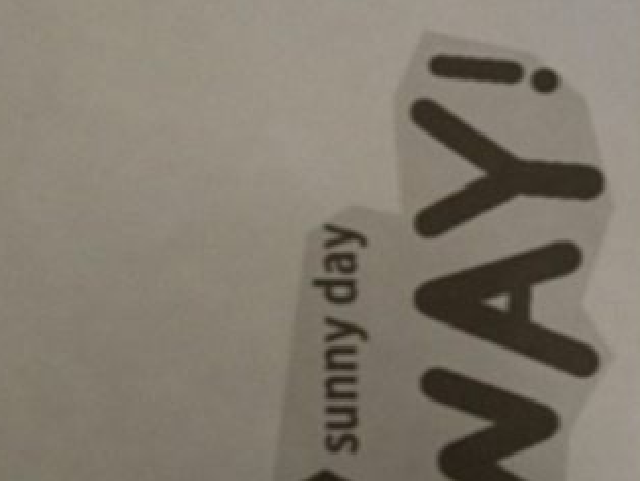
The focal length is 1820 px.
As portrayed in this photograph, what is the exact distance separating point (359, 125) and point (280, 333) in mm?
26

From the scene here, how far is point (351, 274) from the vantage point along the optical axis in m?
0.215

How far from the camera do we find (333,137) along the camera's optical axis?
8.53 inches

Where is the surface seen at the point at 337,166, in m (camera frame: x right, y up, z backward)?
(0.002, 0.009, -0.216)

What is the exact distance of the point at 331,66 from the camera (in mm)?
218

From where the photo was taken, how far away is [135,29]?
0.216 m

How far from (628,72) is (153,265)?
61 mm

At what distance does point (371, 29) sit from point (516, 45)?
0.057 ft

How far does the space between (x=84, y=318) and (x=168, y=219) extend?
15 mm

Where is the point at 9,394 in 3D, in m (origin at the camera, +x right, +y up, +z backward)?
(-0.036, -0.018, -0.211)

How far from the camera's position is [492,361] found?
216 mm

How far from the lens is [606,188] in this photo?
0.219 metres

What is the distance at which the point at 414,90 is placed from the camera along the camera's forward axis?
21.8 centimetres

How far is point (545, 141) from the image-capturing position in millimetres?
219

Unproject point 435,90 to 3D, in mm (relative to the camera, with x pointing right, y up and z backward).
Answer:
(14, 18, -218)

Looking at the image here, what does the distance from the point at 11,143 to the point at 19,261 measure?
14 mm

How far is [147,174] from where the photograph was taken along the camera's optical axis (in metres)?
0.215
